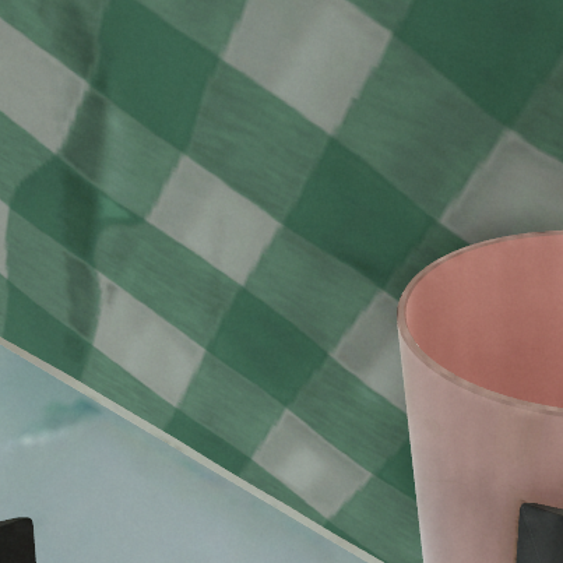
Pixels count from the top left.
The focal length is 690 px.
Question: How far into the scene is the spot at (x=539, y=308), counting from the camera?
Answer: 18.1 centimeters

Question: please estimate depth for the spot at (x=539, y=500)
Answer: 12.2 centimeters

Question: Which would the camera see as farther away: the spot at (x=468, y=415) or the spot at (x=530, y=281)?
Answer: the spot at (x=530, y=281)

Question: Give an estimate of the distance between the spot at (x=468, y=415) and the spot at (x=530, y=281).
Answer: 6.7 centimeters

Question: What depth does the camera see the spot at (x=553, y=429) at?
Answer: 11.3 centimeters

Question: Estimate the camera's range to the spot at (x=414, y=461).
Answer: 15.7 centimeters

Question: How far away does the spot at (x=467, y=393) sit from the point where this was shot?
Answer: 12.2 centimeters

